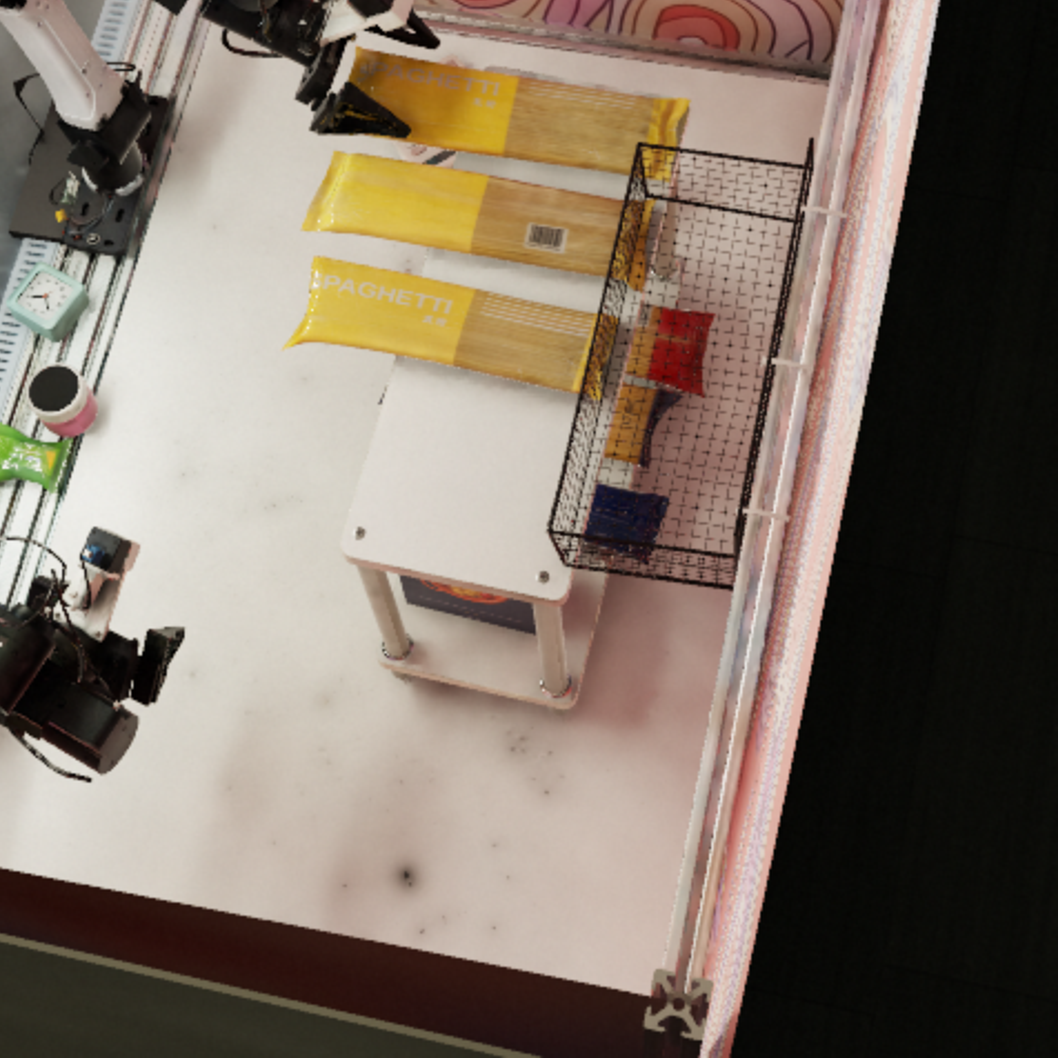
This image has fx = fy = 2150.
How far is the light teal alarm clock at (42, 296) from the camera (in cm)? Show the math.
Physical span ≈ 7.2 cm
Endpoints: (22, 280), (75, 322)
Apparent span = √((75 - 22)² + (322 - 280)²) = 68 px
Distance from the camera = focal length × physical span / apparent span = 2150 × 7.2 / 68 = 227.6 cm
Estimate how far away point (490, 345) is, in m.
1.83
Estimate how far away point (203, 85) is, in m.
2.40
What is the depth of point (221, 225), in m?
2.33
